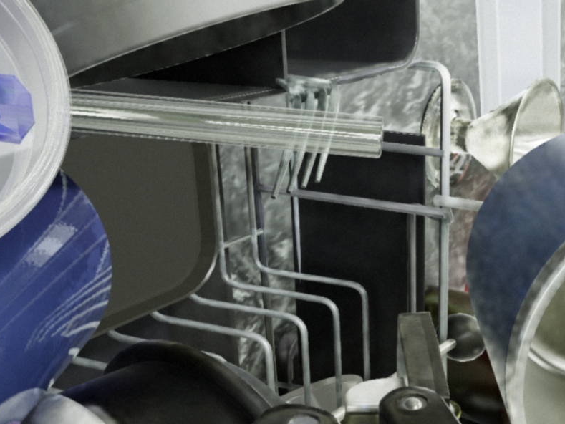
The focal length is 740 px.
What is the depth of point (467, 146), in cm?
63.0
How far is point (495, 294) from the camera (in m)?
0.182
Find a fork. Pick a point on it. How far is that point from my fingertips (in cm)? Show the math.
Where the fingertips would meet: pixel (512, 349), depth ≈ 17.2 cm
Fork: pixel (300, 86), depth ≈ 22.1 cm
Ahead = object depth − fingertip depth = 22.1 − 17.2 = 4.9 cm
Right of the fingertips ≈ -5.2 cm
Down from the fingertips ≈ -7.0 cm
Straight-line distance = √(ahead² + right² + down²) = √(4.9² + (-5.2)² + (-7.0)²) = 10.0 cm
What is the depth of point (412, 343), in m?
0.153
